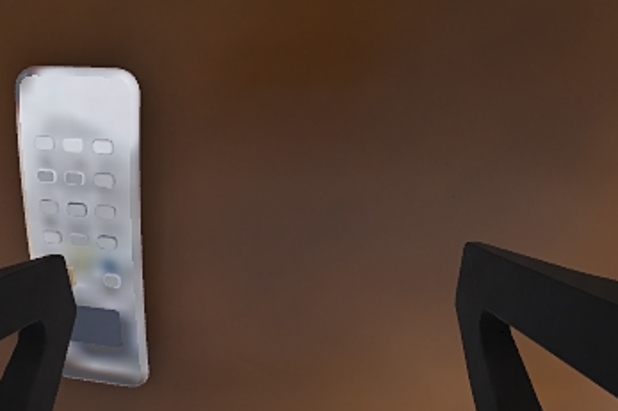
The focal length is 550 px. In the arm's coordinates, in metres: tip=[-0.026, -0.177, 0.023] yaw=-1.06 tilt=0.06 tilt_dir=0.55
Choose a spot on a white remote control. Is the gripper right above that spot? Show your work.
White remote control: at (82, 120)
Going straight down, the gripper lands at: (278, 129)
Gap right in the image ≈ -0.071 m
Gap up in the image ≈ 0.009 m
Image right, in the arm's axes = (cos(yaw), sin(yaw)) = (cos(-1.06), sin(-1.06)) = (0.489, -0.872)
Image up, in the arm's axes = (-sin(yaw), cos(yaw)) = (0.872, 0.489)
Move = gap right * image right + gap up * image up = -0.071 * (0.489, -0.872) + 0.009 * (0.872, 0.489) = (-0.027, 0.066) m
New position = tip + move = (-0.026, -0.177) + (-0.027, 0.066) = (-0.053, -0.111) m
Distance to move = sqrt((-0.027)^2 + 0.066^2) = 0.071 m
Lined up (within 0.02 m)? 0.071 >= 0.02, so no
